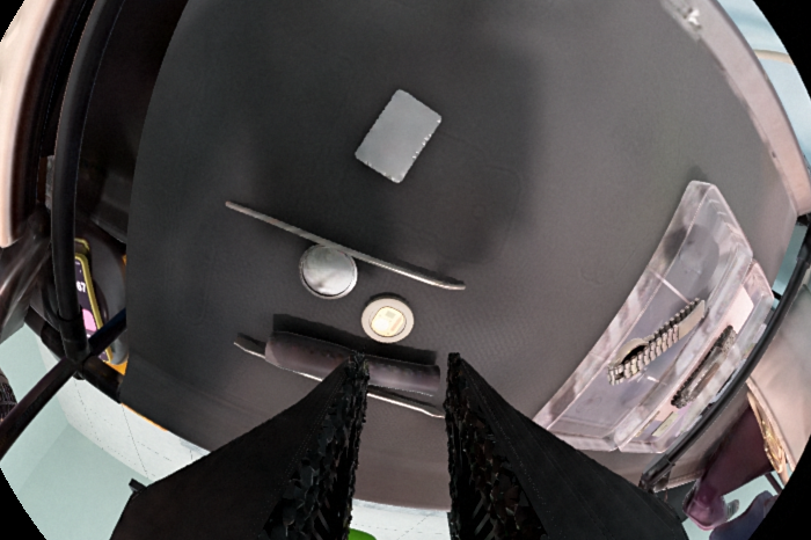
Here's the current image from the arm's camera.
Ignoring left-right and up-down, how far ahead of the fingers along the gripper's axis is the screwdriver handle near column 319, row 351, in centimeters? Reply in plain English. Only counting the approach direction, the screwdriver handle near column 319, row 351 is forward of the fingertip plane by 2.6 cm.
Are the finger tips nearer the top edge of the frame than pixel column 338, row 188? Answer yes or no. No.
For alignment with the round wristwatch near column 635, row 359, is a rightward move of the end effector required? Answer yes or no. Yes
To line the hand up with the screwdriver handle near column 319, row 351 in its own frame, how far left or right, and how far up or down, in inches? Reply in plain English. The alignment correction needed for the screwdriver handle near column 319, row 351 in the end effector's frame is 1.5 in left and 0.7 in down.
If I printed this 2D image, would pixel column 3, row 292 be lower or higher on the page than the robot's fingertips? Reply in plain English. Pixel column 3, row 292 is higher in the 2D image.
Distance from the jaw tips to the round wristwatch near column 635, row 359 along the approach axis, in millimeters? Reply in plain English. The approach-axis offset between the TCP and the round wristwatch near column 635, row 359 is 35 mm.
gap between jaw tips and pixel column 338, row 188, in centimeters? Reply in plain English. The distance from the fingertips to pixel column 338, row 188 is 7.0 cm.
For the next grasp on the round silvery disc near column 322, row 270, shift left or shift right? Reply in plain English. Relative to the gripper, the round silvery disc near column 322, row 270 is on the left.
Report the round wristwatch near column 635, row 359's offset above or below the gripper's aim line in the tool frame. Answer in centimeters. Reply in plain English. The up/down move of the end effector in its own frame that lines it up with the round wristwatch near column 635, row 359 is 4.0 cm down.
